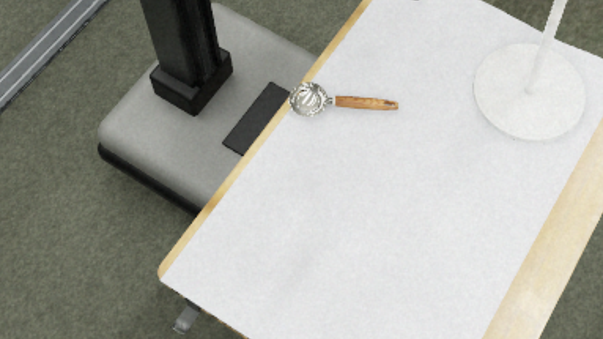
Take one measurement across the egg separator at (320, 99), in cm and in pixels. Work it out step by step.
Physical span ≈ 16.6 cm
Endpoints: (288, 99), (377, 99)
Span in pixels = 377 − 288 = 89 px
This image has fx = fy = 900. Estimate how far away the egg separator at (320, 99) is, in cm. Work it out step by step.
Distance = focal length × physical span / span in pixels = 900 × 16.6 / 89 = 167.9 cm
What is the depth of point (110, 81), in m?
2.40
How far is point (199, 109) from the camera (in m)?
2.11
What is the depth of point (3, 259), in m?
2.13
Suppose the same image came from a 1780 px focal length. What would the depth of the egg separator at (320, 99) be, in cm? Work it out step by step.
Distance = focal length × physical span / span in pixels = 1780 × 16.6 / 89 = 332.0 cm
